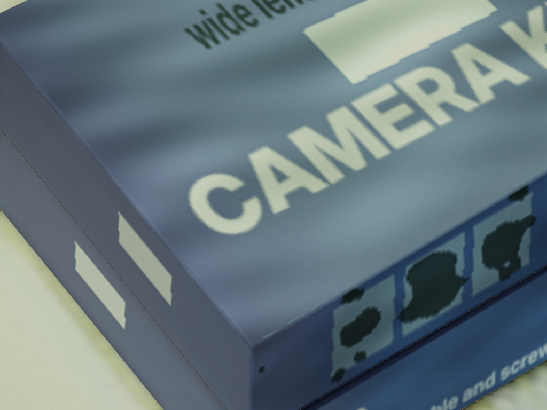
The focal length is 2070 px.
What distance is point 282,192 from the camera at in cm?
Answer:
56.6cm
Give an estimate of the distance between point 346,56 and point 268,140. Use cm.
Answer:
4.1cm
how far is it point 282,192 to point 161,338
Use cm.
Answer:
5.5cm
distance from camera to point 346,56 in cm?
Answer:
60.3cm
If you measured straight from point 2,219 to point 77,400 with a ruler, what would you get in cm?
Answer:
7.7cm
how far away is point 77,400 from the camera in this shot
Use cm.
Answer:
59.9cm
